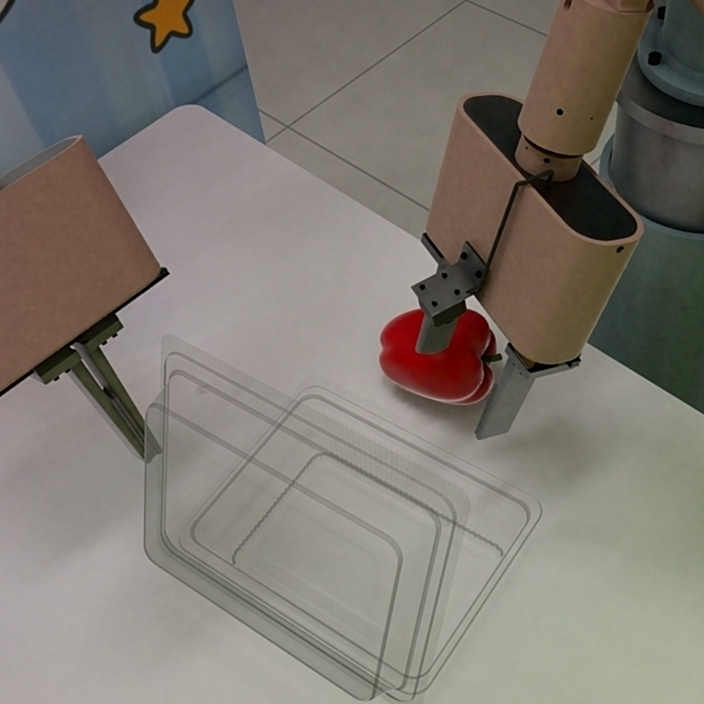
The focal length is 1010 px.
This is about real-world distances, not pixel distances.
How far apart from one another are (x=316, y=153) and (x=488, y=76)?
1.451 ft

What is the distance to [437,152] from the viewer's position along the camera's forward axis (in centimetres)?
216.2

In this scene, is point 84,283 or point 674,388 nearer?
point 84,283

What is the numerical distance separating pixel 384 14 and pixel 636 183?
1802 mm

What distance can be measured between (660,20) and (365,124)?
4.818ft

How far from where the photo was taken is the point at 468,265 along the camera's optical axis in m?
0.63

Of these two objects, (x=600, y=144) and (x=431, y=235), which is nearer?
(x=431, y=235)

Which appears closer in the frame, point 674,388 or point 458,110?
point 458,110

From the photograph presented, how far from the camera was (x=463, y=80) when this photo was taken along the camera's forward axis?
2.30m

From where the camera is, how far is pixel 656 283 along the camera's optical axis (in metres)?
0.89

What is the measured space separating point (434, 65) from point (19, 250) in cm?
190.4

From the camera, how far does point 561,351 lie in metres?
0.60

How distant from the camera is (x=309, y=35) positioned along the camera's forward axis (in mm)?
2483

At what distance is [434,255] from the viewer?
2.244 feet

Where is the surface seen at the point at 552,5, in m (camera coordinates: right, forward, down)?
(0.482, 2.443, -0.833)

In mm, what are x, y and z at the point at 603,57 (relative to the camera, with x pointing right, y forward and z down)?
(129, 519, -151)

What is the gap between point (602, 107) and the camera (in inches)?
21.37

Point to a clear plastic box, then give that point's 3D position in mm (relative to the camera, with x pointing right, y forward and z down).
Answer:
[407,562], at (30, 544, 113)
